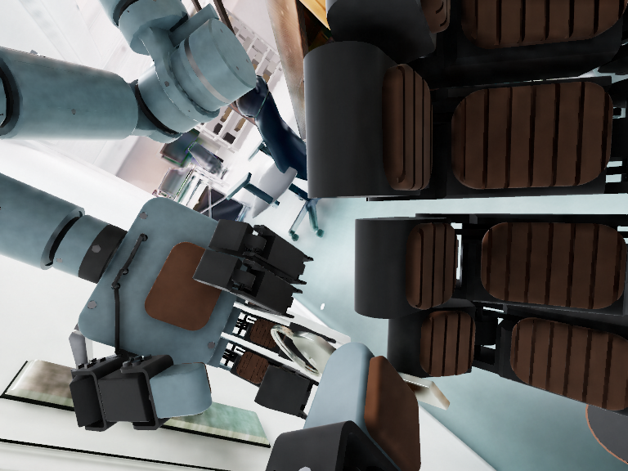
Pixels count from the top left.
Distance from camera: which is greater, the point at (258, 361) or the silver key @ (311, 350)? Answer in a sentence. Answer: The point at (258, 361) lies farther out.
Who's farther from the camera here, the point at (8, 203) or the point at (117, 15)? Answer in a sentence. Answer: The more distant is the point at (117, 15).
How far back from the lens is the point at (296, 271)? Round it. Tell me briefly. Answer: Roughly 9 inches.
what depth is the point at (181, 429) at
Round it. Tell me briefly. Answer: Roughly 17 inches.
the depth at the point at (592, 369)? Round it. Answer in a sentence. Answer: The camera is 3 inches from the point at (592, 369).
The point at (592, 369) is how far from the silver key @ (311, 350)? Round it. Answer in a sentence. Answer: They're about 3 inches apart.
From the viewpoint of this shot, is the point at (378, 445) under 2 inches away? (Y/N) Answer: N
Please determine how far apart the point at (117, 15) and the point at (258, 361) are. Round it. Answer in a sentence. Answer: The distance is about 15 inches.
